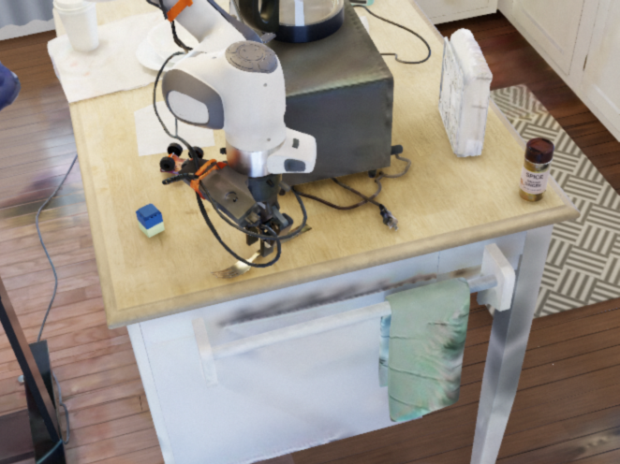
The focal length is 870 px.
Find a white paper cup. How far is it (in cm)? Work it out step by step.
Position in the image: (81, 24)
Edges: (66, 33), (97, 27)
Size in the image = √((97 − 66)² + (33 − 27)²) = 32 px
True size ≈ 6.7 cm
Distance = focal length × true size / size in the image = 870 × 6.7 / 32 = 182.2 cm
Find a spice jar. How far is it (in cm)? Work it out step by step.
Position in the image: (529, 184)
Edges: (529, 202), (542, 137)
Size in the image = √((542 − 529)² + (202 − 137)²) = 66 px
True size ≈ 11.1 cm
Distance = focal length × true size / size in the image = 870 × 11.1 / 66 = 146.3 cm
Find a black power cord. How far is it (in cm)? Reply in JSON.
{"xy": [392, 221], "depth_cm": 144.1}
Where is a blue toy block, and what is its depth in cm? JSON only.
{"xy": [147, 218], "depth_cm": 145.0}
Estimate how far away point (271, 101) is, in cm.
117.3
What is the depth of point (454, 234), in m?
1.431
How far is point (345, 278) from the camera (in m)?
1.462
